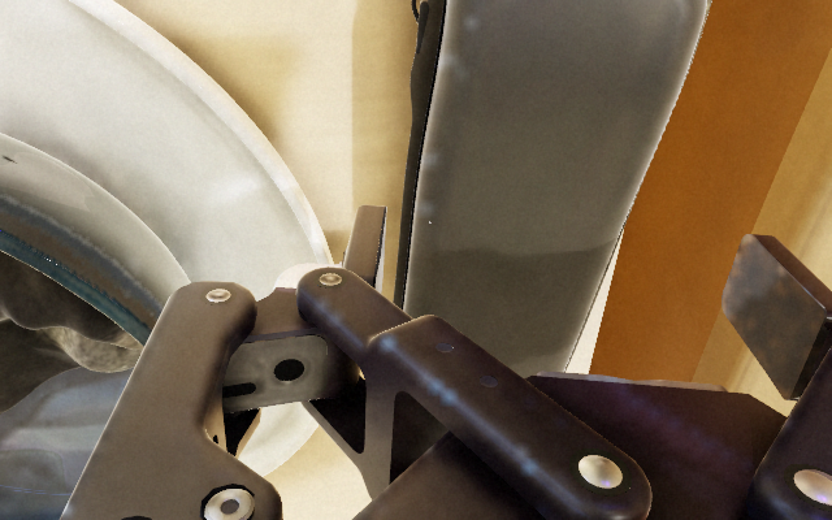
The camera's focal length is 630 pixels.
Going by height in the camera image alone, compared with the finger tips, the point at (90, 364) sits lower.
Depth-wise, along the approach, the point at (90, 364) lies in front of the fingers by 0.3 inches.
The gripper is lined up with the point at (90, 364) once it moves 5.6 inches left and 2.2 inches down.
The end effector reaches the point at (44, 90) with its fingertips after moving 5.8 inches left, 1.1 inches up and 1.2 inches forward.
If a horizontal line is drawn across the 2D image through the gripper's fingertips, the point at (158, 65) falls above it.
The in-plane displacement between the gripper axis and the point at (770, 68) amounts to 4.7 inches right and 0.5 inches up.
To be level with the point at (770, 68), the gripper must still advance 5.9 inches.
